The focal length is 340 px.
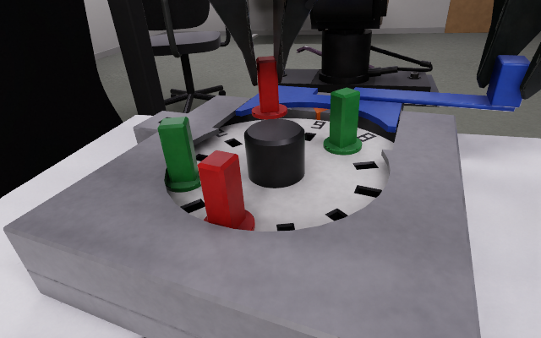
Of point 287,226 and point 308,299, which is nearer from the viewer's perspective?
point 308,299

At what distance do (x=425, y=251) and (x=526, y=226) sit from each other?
122 mm

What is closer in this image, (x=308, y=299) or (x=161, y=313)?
(x=308, y=299)

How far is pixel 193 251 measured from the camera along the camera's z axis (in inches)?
5.33

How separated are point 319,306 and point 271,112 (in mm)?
149

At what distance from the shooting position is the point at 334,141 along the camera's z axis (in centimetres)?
22.1

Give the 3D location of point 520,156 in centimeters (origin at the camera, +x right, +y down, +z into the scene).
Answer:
(20.2, -1.0, 27.4)

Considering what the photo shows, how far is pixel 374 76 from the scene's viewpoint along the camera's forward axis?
43.9cm

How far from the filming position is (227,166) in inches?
5.43

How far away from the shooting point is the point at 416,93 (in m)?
0.269

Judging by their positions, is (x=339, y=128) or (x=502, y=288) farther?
(x=339, y=128)

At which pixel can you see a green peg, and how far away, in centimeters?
(180,158), 18.6 centimeters

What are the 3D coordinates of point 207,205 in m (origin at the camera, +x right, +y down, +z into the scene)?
(-0.028, 0.016, 0.148)

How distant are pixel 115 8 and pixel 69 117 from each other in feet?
1.360

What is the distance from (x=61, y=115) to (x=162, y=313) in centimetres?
128.2

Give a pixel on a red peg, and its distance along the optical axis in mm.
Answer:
(269, 88), 224 mm

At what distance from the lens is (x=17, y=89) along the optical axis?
102.3 centimetres

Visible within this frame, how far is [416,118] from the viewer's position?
237 mm

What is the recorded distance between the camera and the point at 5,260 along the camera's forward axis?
203mm
